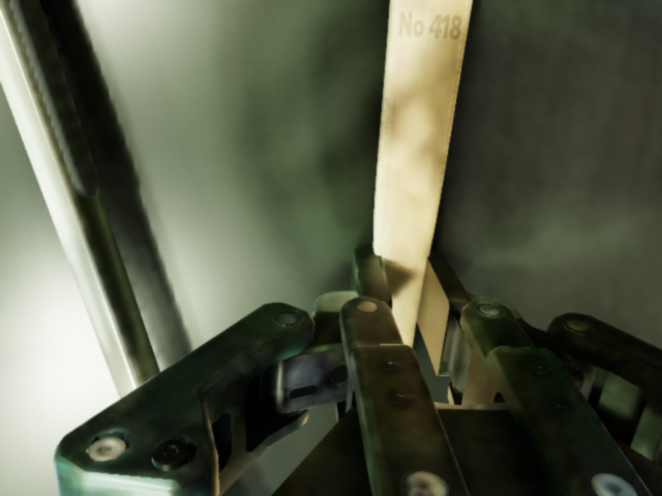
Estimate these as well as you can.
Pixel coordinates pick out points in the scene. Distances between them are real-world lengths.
> What is the distance between pixel (277,296) and pixel (2,333), measured point to point?
Approx. 3.4 inches
> depth from camera for pixel (601,415)
Approx. 5.0 inches
> What's the spatial distance between pixel (324,264) and pixel (548,171)?
Approx. 2.8 inches
> I want to know how far pixel (591,444) is from the camera.
Approx. 3.3 inches
> i need the depth for pixel (277,296)
Approx. 6.9 inches
> How far is pixel (591,444) from pixel (116,273)?
Approx. 4.8 inches
